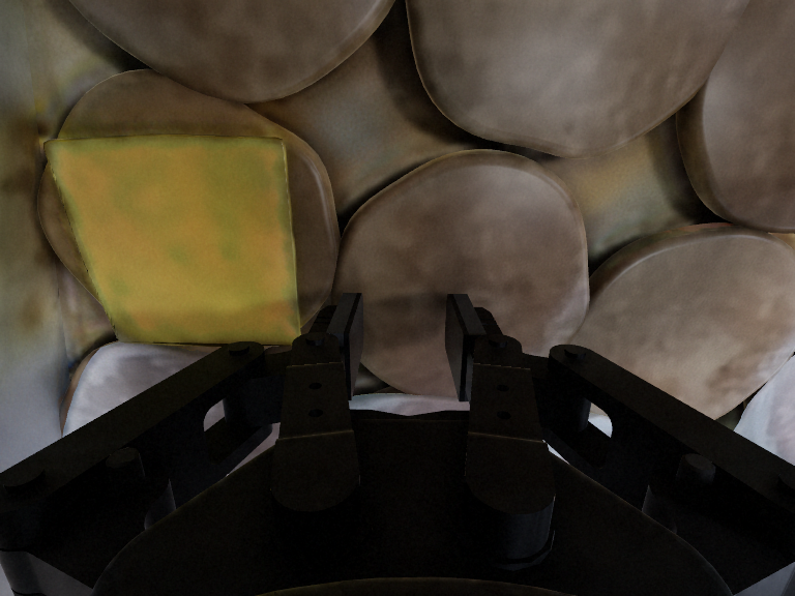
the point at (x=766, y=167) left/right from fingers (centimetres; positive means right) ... 12.0
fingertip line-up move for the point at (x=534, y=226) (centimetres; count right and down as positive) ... 4.5, -3.3
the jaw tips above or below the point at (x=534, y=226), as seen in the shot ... below
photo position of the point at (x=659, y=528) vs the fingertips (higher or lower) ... lower
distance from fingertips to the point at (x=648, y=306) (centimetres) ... 9.7
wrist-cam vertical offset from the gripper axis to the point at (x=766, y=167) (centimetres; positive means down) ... -5.3
